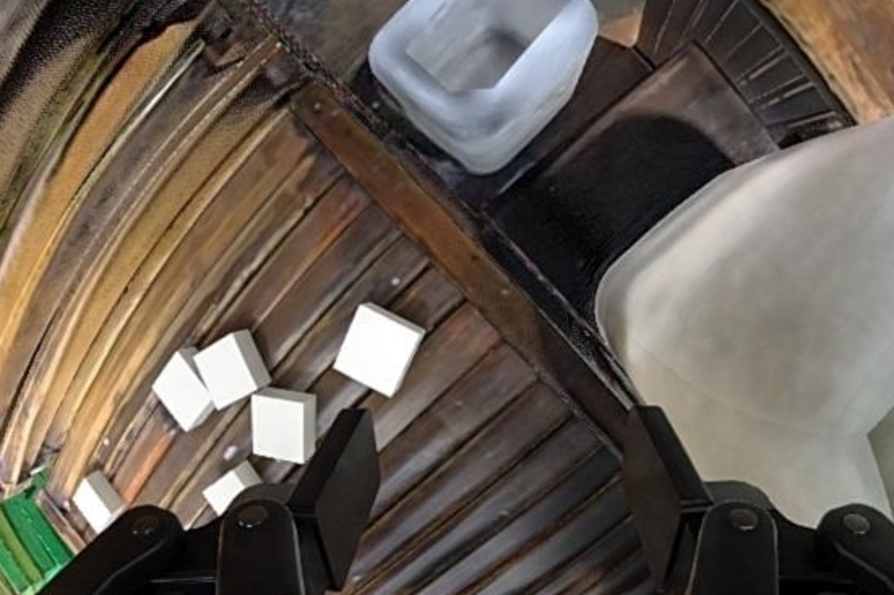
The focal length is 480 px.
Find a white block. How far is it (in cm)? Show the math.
Location: (385, 365)
Endpoints: (361, 382), (395, 314)
Span in pixels = √((395 - 361)² + (382 - 314)²) = 76 px
Actual span ≈ 5.3 cm
Distance from the camera = focal length · actual span / span in pixels = 480 · 5.3 / 76 = 33.5 cm
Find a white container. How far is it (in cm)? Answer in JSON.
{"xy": [508, 44], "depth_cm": 80.8}
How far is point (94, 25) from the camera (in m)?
0.121
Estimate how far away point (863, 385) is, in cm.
12.3
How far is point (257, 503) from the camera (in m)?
0.065
